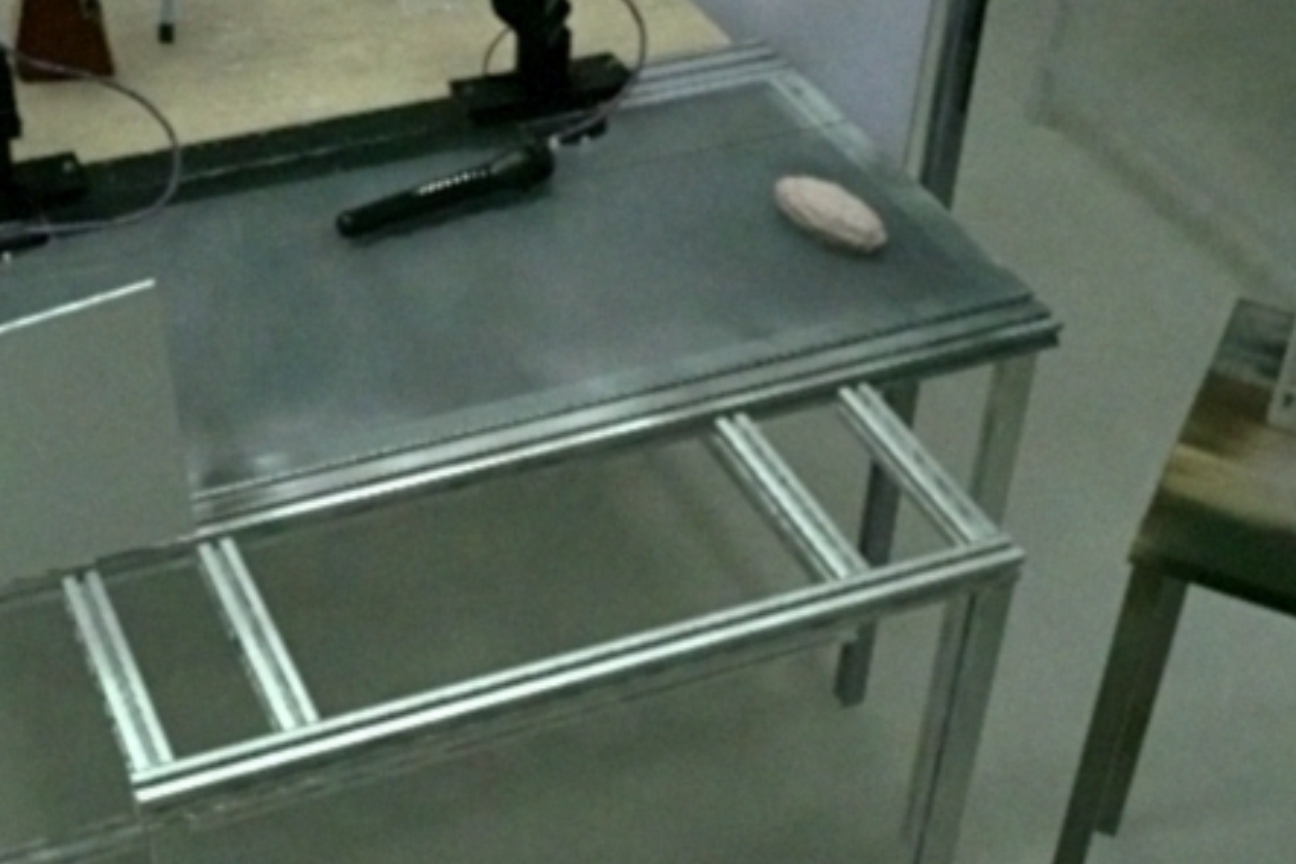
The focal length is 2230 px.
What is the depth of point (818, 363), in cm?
205.6
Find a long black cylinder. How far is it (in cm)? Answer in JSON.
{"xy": [383, 214], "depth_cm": 218.8}
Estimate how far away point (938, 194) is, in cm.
231.5
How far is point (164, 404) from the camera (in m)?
1.751
